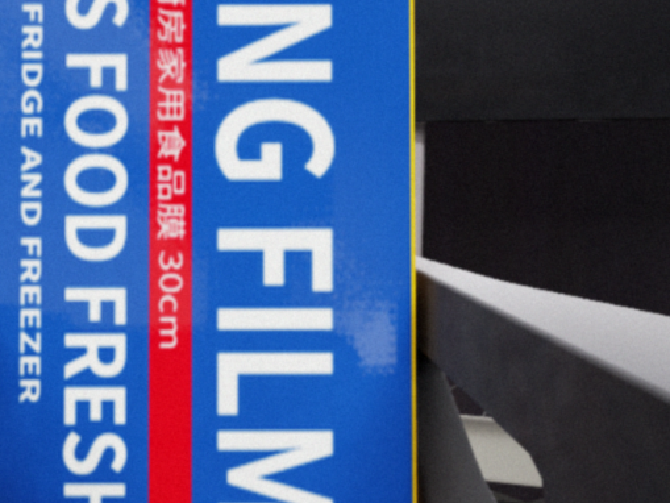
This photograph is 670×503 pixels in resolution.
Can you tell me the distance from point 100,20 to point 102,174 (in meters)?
0.018

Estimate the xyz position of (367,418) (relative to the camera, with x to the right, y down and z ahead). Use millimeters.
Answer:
(4, 19, 78)

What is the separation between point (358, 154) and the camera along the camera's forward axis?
0.258 ft

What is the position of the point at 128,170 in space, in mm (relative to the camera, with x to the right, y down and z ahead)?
(-24, -9, 77)

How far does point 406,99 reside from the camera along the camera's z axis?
79 millimetres

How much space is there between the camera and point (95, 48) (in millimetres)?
77

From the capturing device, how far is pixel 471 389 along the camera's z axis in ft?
0.211

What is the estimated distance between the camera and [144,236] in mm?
77

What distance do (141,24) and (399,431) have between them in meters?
0.055

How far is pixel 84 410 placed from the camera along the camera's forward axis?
76 mm

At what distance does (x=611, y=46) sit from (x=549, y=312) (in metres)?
1.512

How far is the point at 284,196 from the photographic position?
0.078 meters

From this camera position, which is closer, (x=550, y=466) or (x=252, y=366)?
(x=550, y=466)

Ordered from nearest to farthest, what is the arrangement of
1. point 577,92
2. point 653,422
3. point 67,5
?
point 653,422
point 67,5
point 577,92

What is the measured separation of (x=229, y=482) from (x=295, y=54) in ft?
0.162

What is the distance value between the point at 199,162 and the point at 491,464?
1.654 metres

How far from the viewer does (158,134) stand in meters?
0.077

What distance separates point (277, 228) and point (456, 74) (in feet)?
4.804

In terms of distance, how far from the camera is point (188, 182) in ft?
0.253

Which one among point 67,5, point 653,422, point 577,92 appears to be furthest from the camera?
point 577,92

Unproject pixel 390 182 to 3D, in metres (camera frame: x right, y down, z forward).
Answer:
(0.006, -0.008, 0.079)

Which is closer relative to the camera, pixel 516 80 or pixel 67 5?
pixel 67 5

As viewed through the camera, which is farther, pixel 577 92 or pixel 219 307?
pixel 577 92
